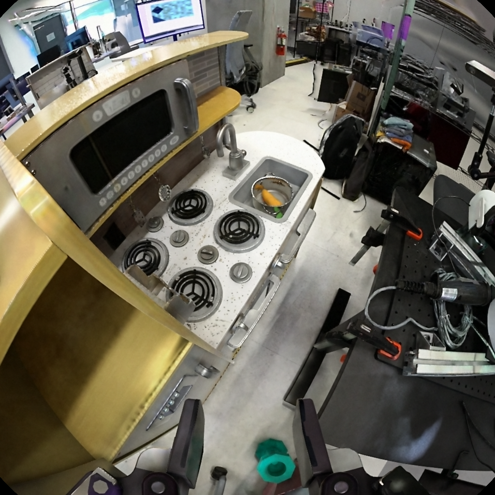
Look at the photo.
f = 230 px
Hey, is the microwave door @ (109,137) within 89 cm of your fingertips right now? Answer yes or no.

Yes

hmm, the spot at pixel (64,332)... left of my hand or right?

Left

How far is the spot at pixel (107,78) from where the picture was taken?

25.5 cm

how far till the fingertips are even with the grey cable @ (445,320)

19.1 cm

The spot at pixel (107,78) — how much sideways and how much up or down to line up?

22.6 cm to the left; 29.3 cm up

Project the fingertip-to-spot at pixel (64,332) vector onto the approach axis: how long is it?

17.6 cm

How far do I need to slide sideways to line up with the grey cable @ (445,320)?

36.0 cm to the right

